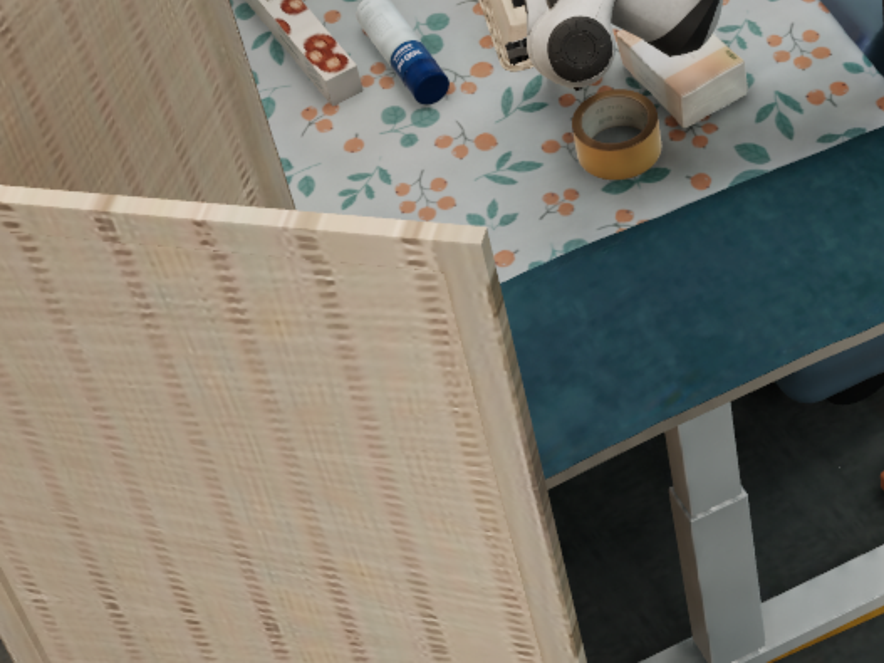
The yellow tape roll has a width of 0.10 metres.
The estimated depth of the yellow tape roll from the camera is 2.91 metres.
